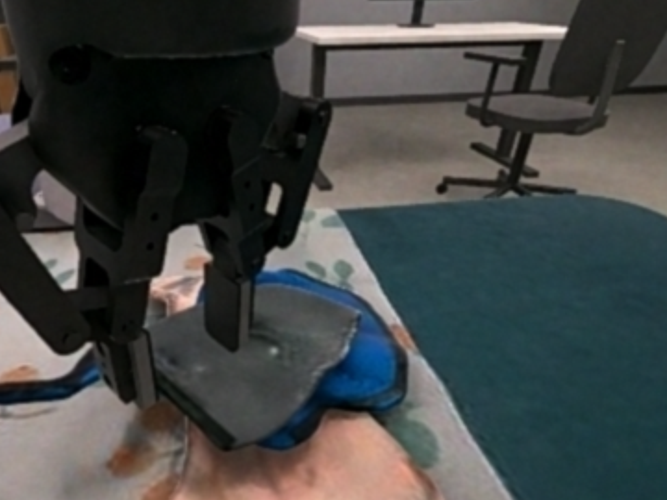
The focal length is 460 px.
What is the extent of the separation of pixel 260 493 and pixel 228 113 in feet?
0.484

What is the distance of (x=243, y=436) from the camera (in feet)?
0.572

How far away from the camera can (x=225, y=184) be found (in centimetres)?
14.4

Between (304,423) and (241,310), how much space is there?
0.059 m

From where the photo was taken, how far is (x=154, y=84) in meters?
0.112

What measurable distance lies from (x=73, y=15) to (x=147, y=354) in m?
0.105

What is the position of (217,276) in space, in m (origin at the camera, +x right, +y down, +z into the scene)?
(-0.051, 0.012, 0.180)

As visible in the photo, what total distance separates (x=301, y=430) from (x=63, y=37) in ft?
0.544

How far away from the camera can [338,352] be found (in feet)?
0.774

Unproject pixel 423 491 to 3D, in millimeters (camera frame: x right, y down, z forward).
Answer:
(32, 100, 191)

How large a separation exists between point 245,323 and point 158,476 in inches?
3.17

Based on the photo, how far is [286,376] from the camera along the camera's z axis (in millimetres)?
213

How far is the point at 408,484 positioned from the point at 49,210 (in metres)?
0.388

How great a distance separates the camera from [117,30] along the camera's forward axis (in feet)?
0.283

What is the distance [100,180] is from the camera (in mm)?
109

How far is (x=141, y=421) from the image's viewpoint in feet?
0.690

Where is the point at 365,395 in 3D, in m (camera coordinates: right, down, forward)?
(0.011, 0.073, 0.227)

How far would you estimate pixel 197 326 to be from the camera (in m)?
0.233
